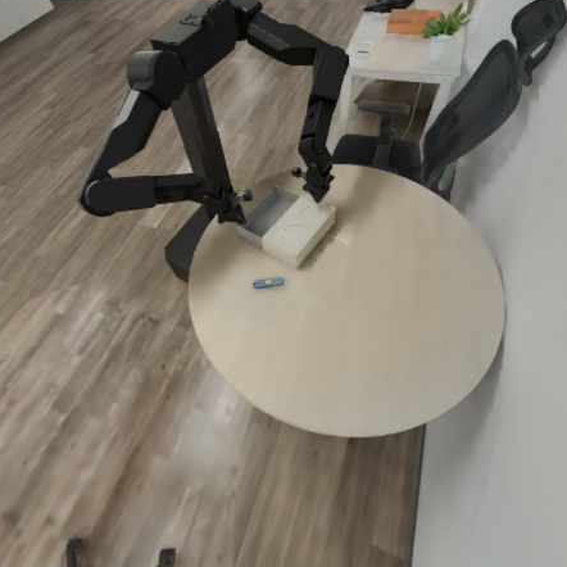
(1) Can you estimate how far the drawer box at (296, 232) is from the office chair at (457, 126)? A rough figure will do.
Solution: 98cm
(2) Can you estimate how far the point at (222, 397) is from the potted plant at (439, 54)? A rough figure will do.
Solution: 206cm
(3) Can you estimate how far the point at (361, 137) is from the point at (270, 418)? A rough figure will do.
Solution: 156cm
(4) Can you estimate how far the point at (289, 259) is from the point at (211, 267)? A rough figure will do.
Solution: 28cm
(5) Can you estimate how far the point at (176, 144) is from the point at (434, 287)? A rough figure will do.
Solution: 241cm
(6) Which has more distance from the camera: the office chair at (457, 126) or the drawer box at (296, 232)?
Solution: The office chair
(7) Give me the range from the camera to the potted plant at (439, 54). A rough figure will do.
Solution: 163cm
